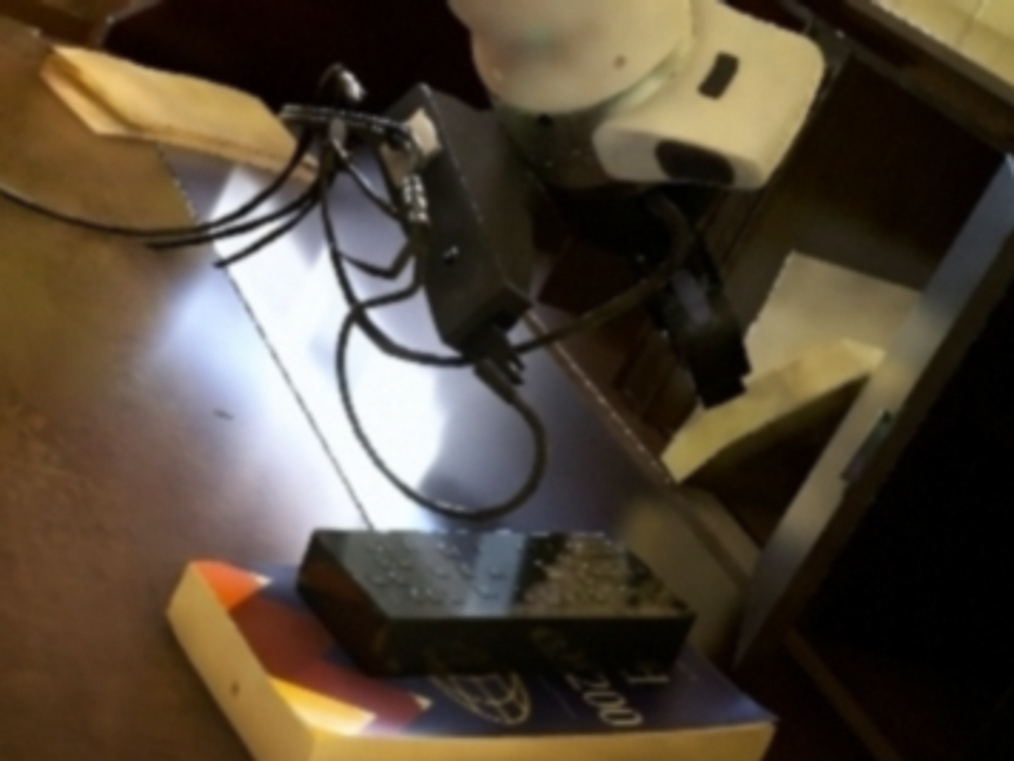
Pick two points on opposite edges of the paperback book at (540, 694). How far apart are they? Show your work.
Real size ≈ 20.2 cm
Edges: (202, 682), (754, 702)
Size in the image = sqrt((754 - 202)^2 + (702 - 682)^2) = 552 px
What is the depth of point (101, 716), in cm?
65.6
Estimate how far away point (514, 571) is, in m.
0.71
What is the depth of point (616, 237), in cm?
86.9
